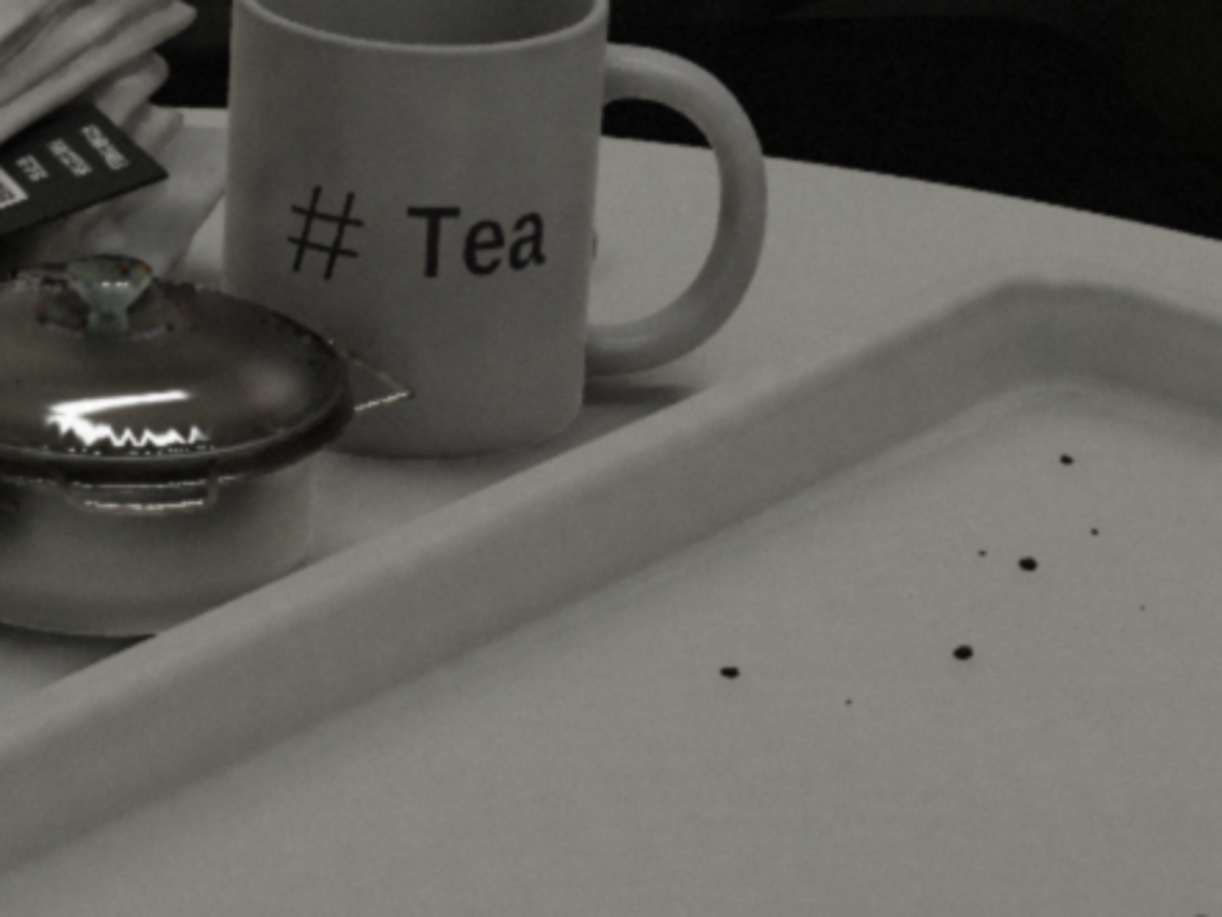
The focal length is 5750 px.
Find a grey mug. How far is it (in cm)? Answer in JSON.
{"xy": [419, 245], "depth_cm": 123.0}
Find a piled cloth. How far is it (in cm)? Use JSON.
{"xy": [106, 37], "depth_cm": 130.6}
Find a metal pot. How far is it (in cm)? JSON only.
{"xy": [250, 447], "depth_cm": 114.6}
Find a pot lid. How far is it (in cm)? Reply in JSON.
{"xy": [117, 353], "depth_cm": 115.9}
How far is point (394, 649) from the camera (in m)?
1.120
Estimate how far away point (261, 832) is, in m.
1.071
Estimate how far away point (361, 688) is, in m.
1.114
